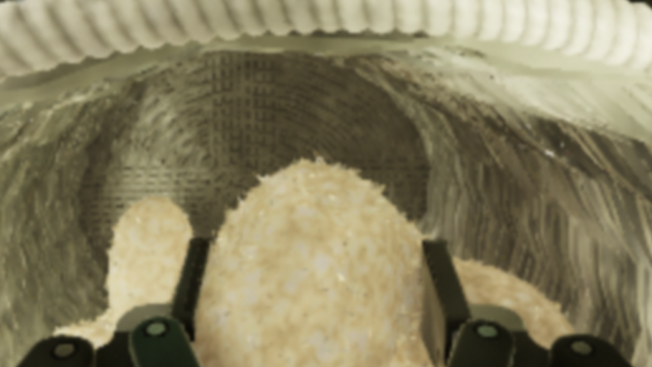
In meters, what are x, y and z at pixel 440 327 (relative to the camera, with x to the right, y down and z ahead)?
(0.027, 0.035, 0.164)

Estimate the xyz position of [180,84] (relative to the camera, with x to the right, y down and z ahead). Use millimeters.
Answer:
(-74, -50, 338)

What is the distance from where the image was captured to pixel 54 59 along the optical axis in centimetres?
6.9

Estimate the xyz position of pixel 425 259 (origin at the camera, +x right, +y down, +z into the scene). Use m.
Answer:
(0.026, 0.020, 0.182)

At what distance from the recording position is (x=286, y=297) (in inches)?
5.90

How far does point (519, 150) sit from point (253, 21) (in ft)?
0.591

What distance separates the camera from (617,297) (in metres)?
0.223

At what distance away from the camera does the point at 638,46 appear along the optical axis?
7.8cm

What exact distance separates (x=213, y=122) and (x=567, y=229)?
7.14 inches

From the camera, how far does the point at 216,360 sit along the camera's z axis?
149mm

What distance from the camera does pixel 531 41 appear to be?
3.02 inches

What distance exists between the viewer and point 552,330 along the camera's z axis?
0.211 m

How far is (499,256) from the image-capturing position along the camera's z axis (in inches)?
11.99

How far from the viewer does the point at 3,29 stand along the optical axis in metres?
0.066

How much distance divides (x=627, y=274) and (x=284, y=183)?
0.379 feet

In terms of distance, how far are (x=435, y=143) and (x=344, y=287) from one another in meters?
0.202
